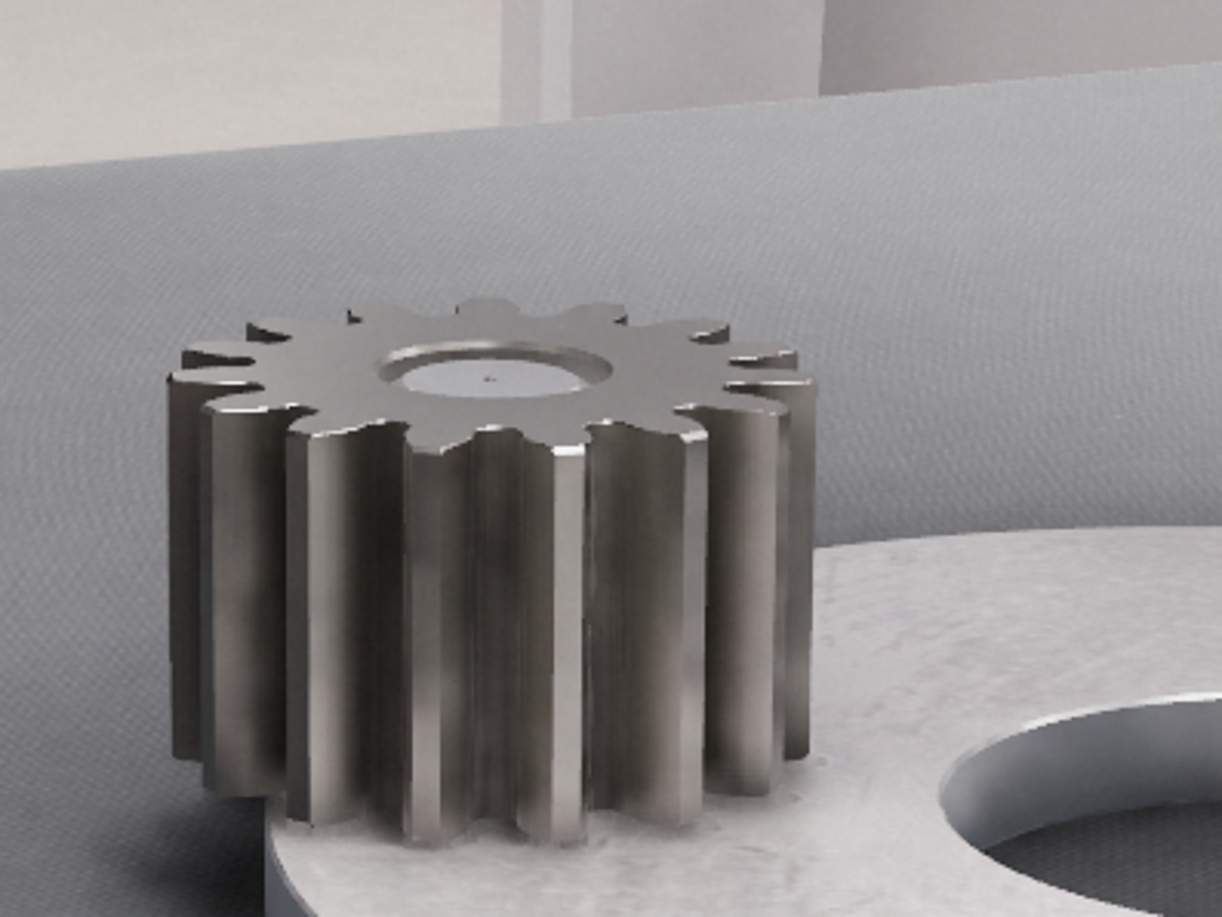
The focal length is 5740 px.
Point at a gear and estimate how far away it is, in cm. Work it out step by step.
Pixel: (552, 650)
Edges: (169, 570), (812, 570)
Span in pixels = 812 - 169 = 643 px
Physical span ≈ 4.2 cm
Depth = focal length × physical span / span in pixels = 5740 × 4.2 / 643 = 37.5 cm
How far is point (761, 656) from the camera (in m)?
0.365
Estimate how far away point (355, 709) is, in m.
0.361
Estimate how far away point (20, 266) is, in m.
0.553
